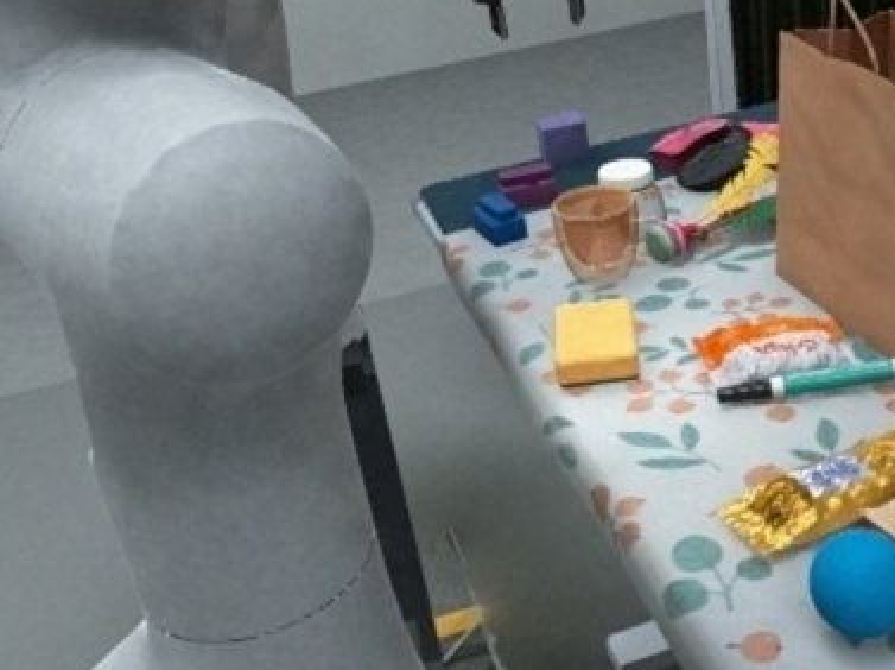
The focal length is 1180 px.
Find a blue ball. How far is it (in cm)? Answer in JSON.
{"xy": [853, 578], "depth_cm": 64.3}
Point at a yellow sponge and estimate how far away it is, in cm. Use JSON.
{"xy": [597, 359], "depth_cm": 94.1}
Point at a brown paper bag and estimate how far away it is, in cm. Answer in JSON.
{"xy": [870, 215], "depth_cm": 91.8}
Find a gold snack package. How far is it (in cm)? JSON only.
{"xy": [760, 516], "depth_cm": 76.2}
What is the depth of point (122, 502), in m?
0.485
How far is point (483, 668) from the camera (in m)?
1.673
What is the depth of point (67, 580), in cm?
196.9
